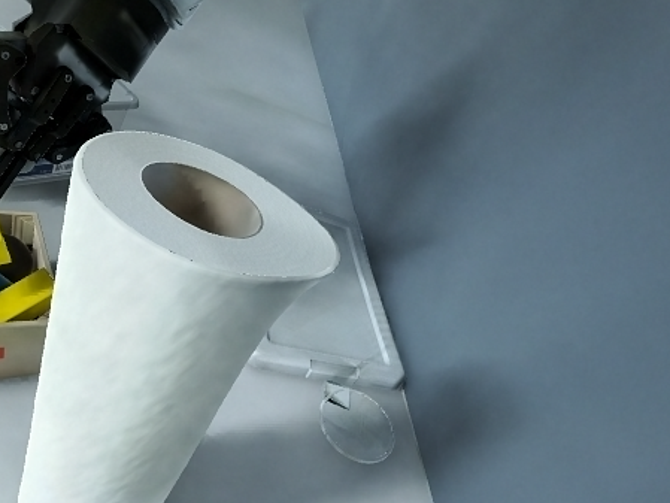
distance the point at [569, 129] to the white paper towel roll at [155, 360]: 43.0 cm
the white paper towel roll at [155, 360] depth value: 19.1 cm
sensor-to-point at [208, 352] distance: 19.5 cm
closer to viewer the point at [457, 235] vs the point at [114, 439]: The point at [114, 439]
